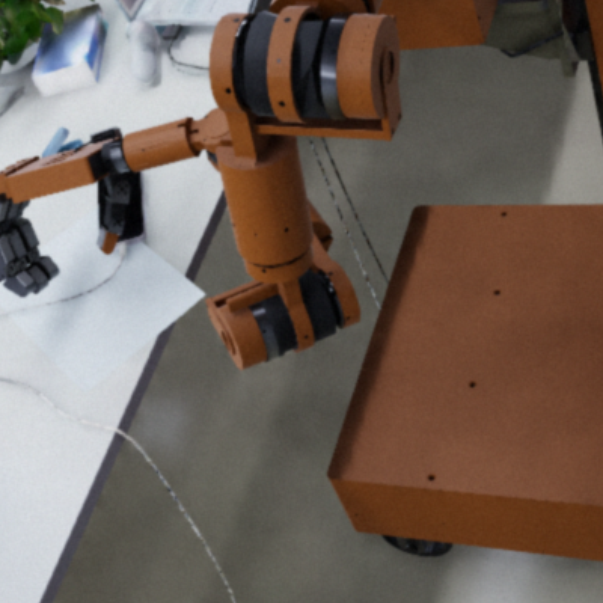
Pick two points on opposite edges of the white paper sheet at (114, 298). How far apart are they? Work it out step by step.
Actual span ≈ 21.0 cm
Edges: (46, 354), (163, 259)
Span in pixels = √((163 - 46)² + (354 - 259)²) = 151 px
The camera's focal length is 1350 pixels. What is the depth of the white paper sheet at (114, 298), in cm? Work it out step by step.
Distance from the camera = focal length · actual span / span in pixels = 1350 · 21.0 / 151 = 187.7 cm
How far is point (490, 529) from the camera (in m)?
2.026
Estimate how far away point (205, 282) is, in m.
2.933
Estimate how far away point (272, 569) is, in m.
2.392
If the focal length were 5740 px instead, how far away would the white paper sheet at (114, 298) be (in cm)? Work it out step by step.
Distance from the camera = focal length · actual span / span in pixels = 5740 · 21.0 / 151 = 798.3 cm
